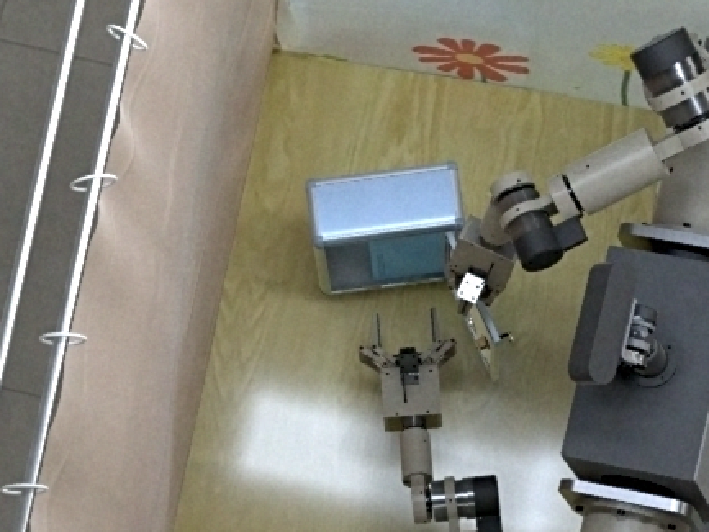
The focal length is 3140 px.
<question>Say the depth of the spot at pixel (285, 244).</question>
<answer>Approximately 4.63 metres.</answer>
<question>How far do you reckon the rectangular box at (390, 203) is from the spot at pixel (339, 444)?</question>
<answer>Approximately 0.41 metres.</answer>
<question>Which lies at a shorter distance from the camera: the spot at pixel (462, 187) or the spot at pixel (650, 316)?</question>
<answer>The spot at pixel (650, 316).</answer>
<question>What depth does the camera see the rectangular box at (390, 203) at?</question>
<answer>Approximately 4.35 metres.</answer>
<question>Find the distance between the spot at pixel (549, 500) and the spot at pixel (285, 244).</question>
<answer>Approximately 0.54 metres.</answer>
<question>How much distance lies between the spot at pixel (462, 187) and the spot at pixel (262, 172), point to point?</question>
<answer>Approximately 0.30 metres.</answer>
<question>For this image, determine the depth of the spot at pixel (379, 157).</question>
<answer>Approximately 4.66 metres.</answer>
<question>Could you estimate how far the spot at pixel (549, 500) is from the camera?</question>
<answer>Approximately 4.53 metres.</answer>
